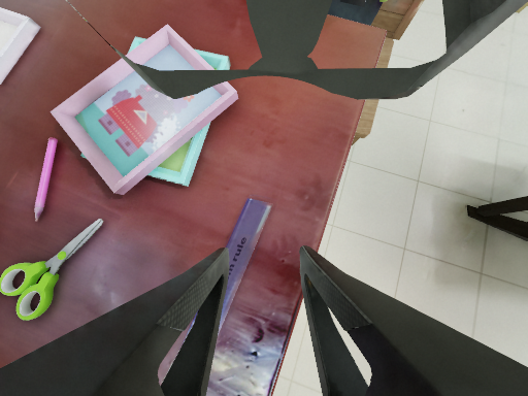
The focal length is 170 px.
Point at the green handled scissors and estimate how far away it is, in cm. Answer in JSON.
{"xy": [44, 303], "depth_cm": 18.9}
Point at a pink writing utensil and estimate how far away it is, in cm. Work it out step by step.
Location: (41, 195)
Endpoints: (36, 221), (53, 138)
Span in pixels = sqrt((53 - 36)^2 + (221 - 138)^2) = 85 px
Actual span ≈ 10.9 cm
Distance = focal length * actual span / span in pixels = 170 * 10.9 / 85 = 21.8 cm
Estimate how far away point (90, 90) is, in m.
0.210
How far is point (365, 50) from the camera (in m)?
0.238
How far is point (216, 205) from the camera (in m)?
0.209
